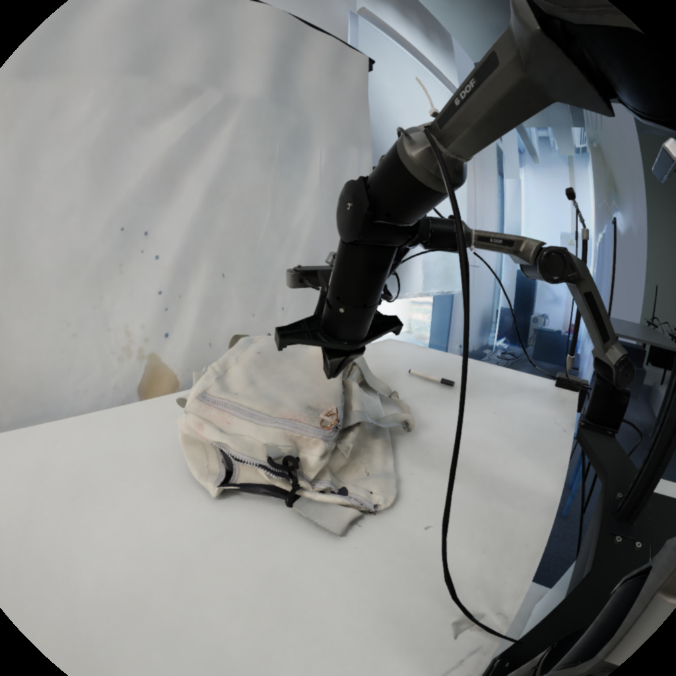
Camera-to-cream bag seen at (267, 415) range (inches)? Answer: 14.4
Camera-to-point (478, 494) range (inches)? Answer: 13.7
Camera-to-point (270, 183) range (inches)? Answer: 28.6
Camera-to-point (346, 503) range (inches)? Answer: 12.8
